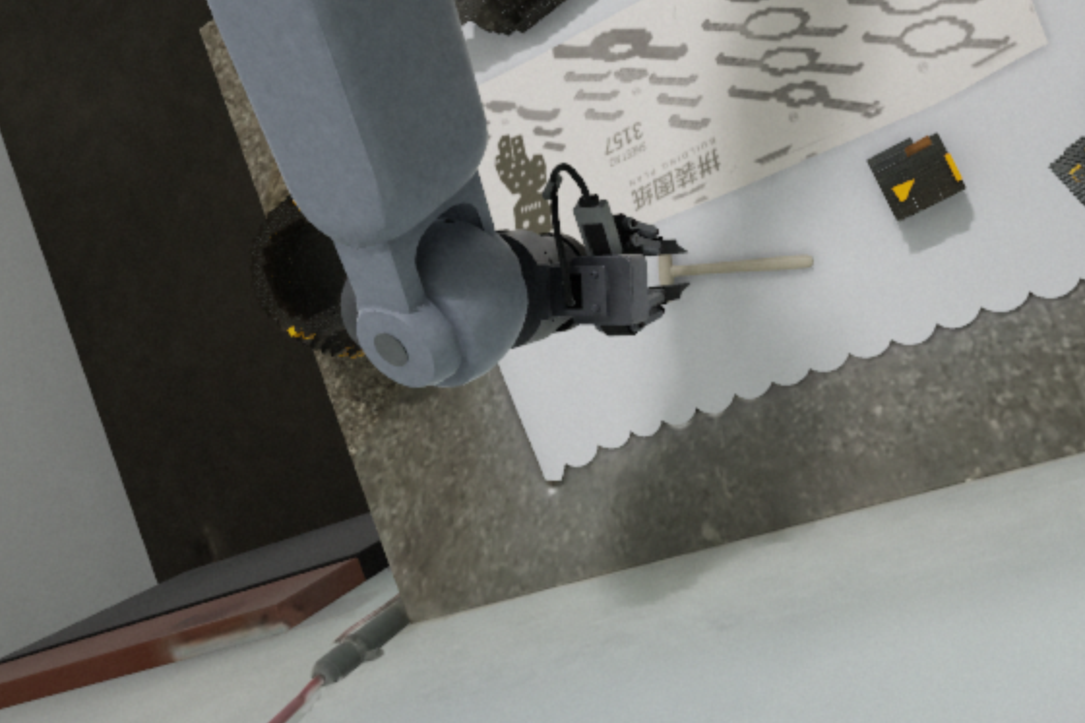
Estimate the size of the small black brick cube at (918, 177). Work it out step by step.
Physical size: about 5.8 cm
Opposite edges: (900, 141), (932, 205)
Size in the image = sqrt((932 - 900)^2 + (205 - 141)^2) = 72 px
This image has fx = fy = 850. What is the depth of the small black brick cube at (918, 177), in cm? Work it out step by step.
Distance from the camera = focal length * physical size / size in the image = 850 * 5.8 / 72 = 68.5 cm
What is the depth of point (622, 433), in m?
0.804
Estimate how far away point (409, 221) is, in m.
0.422
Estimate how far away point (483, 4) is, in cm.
76.8
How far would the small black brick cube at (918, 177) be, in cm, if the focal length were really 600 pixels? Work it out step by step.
Distance from the camera = focal length * physical size / size in the image = 600 * 5.8 / 72 = 48.3 cm
